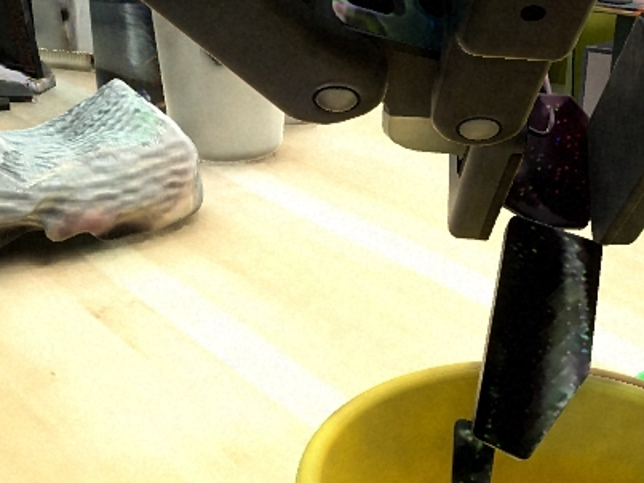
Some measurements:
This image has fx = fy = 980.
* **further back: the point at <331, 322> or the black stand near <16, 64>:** the black stand near <16, 64>
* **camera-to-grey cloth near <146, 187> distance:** 53.3 cm
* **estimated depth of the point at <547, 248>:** 16.0 cm
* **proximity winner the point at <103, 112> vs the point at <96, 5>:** the point at <103, 112>
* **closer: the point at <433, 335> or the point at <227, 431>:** the point at <227, 431>
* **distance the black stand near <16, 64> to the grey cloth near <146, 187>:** 41.3 cm
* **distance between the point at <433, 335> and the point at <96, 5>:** 46.3 cm
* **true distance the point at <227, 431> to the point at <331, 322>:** 10.1 cm
